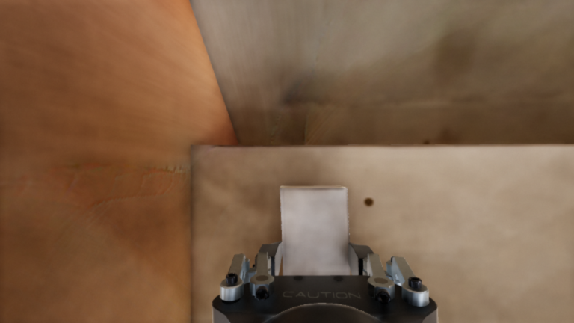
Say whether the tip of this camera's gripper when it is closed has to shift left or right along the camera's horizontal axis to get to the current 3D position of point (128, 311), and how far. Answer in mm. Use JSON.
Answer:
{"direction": "left", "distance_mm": 141}

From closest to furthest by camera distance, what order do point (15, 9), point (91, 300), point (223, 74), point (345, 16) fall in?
1. point (15, 9)
2. point (91, 300)
3. point (345, 16)
4. point (223, 74)

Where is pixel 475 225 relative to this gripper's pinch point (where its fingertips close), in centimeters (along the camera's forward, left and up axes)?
(0.4, -14.4, 1.6)

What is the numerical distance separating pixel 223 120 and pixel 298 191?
195 millimetres

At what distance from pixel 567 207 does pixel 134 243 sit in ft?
1.158

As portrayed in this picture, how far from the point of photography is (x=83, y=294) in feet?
0.511

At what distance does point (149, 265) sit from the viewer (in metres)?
0.211

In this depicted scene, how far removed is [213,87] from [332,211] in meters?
0.221

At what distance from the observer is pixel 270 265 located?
0.539 ft

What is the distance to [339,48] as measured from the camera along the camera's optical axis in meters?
0.283

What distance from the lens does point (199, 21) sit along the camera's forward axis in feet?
0.918

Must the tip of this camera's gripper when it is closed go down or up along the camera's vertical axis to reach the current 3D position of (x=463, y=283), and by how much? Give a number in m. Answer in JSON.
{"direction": "down", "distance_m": 0.037}

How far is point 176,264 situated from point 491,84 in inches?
15.40

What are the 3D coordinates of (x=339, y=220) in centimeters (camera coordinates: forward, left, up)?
(20.0, -4.1, -4.6)

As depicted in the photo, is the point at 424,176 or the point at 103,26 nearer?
the point at 103,26

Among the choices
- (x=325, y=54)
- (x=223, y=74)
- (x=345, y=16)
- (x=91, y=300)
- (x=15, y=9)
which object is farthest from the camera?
(x=223, y=74)

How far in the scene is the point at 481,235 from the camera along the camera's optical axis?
226mm

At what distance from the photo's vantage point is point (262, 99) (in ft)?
1.127

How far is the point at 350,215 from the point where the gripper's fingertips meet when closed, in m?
0.048

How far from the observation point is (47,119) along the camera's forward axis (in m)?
0.135

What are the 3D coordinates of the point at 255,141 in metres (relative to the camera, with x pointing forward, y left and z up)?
(0.403, 0.050, 0.031)

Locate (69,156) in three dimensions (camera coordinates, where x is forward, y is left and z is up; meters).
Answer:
(0.146, 0.125, 0.003)

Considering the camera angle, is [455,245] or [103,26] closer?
[103,26]

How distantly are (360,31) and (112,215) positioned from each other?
27.8cm

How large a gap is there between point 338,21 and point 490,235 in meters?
0.247

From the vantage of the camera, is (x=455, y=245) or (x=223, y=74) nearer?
(x=455, y=245)

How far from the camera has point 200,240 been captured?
0.271 m
